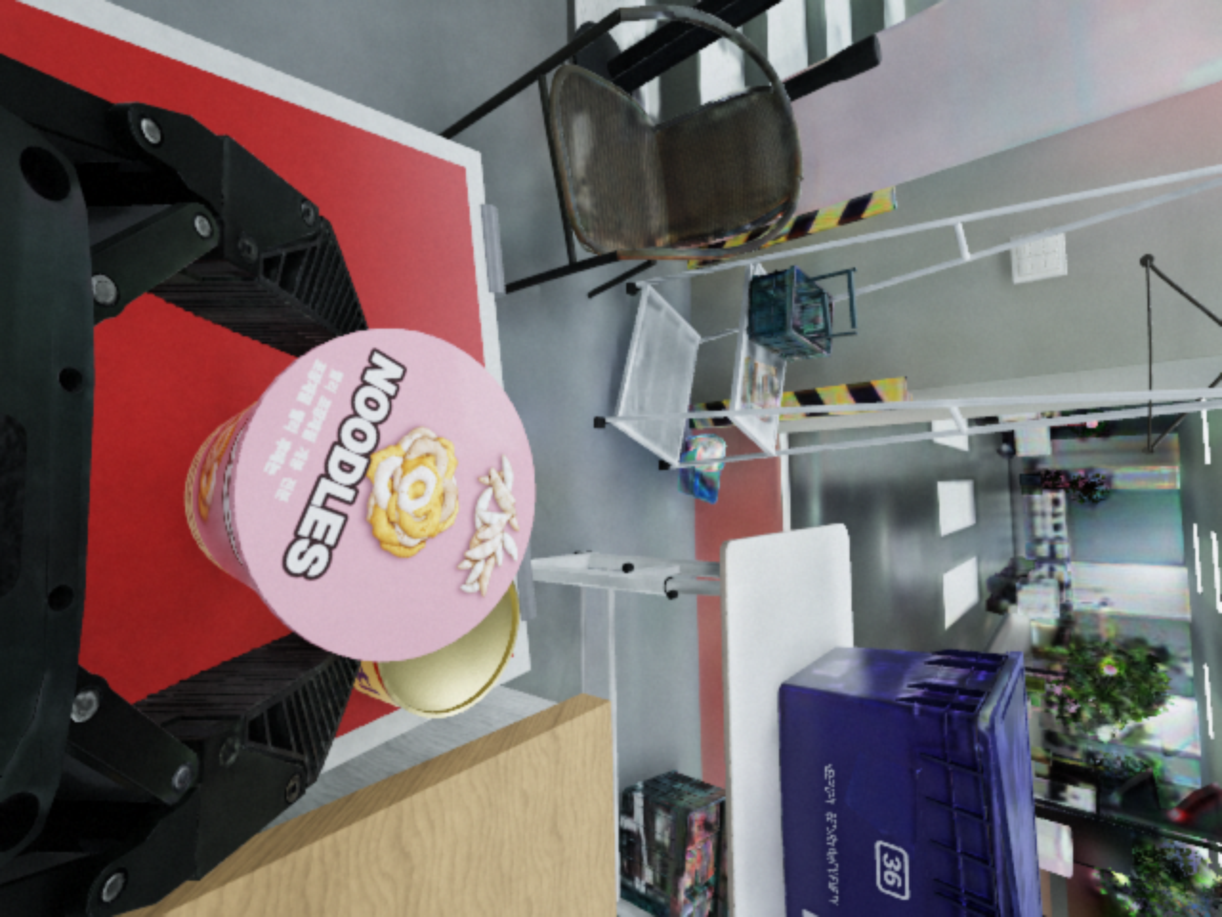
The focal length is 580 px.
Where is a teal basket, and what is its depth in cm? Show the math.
Position in the image: (778, 319)
Endpoints: (748, 315), (857, 312)
Span in pixels = sqrt((857 - 748)**2 + (315 - 312)**2) = 109 px
Real span ~ 30.2 cm
Depth = focal length * real span / span in pixels = 580 * 30.2 / 109 = 160.7 cm
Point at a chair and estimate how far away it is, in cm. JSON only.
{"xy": [652, 170], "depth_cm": 145.7}
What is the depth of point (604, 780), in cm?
40.7
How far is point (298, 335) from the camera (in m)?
0.150
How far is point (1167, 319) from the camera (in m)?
1.424
